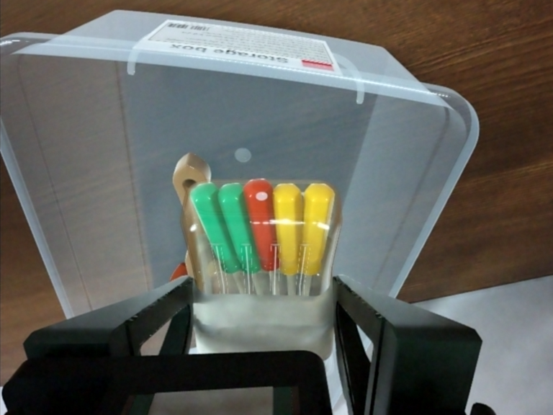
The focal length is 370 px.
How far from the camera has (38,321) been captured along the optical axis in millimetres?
399

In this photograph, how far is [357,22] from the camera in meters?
0.209

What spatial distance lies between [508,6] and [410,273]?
0.742ft

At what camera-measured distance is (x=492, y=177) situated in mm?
279

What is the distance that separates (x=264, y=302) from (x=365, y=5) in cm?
16.8

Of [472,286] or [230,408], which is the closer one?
[230,408]

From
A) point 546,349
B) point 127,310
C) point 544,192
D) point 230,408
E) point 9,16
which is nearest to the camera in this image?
point 230,408

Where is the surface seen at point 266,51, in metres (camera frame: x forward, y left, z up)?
(0.156, 0.004, 0.066)

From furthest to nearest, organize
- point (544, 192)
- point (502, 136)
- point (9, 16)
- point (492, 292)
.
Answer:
1. point (492, 292)
2. point (544, 192)
3. point (502, 136)
4. point (9, 16)

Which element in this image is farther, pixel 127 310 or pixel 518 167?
pixel 518 167

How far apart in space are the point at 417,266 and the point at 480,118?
0.149 m

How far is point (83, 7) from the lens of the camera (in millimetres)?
204

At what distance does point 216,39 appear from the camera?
162mm

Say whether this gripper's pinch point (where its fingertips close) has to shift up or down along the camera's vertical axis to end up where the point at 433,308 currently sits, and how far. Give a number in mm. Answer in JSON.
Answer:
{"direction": "down", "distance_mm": 65}

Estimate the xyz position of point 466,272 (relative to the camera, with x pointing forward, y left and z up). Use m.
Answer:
(0.350, -0.180, -0.062)

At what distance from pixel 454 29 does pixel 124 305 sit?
0.221 meters

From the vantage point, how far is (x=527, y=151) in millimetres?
265

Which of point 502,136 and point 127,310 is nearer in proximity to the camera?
point 127,310

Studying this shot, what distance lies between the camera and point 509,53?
22.1 centimetres

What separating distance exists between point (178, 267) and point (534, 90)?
0.975 ft

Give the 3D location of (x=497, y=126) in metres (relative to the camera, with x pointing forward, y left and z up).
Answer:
(0.252, -0.150, 0.055)

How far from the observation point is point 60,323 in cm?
9.7

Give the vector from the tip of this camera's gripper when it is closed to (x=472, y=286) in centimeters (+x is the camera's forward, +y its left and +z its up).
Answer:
(19.6, -19.8, -4.2)

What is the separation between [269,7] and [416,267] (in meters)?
0.256

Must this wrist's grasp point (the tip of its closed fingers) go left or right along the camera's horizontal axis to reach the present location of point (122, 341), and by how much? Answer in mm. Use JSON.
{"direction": "left", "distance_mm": 34}

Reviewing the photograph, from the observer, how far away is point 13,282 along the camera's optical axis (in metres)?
0.356

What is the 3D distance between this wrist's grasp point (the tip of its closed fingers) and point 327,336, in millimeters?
36
